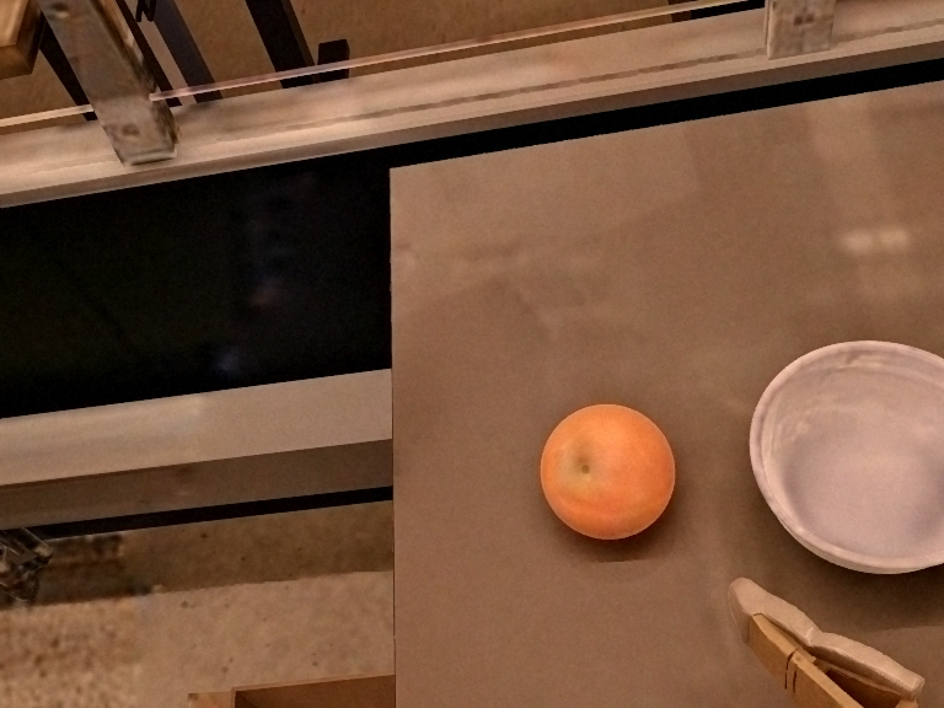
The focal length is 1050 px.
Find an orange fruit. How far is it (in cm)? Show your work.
Location: (612, 468)
Edge pixels: (607, 404), (607, 539)
Apparent span = 539 - 404 = 135 px
Real span ~ 7.3 cm
Distance from the camera = focal length * real span / apparent span = 1050 * 7.3 / 135 = 56.8 cm
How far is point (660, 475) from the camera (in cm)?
55.9
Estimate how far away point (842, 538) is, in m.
0.564
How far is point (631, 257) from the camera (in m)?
0.708
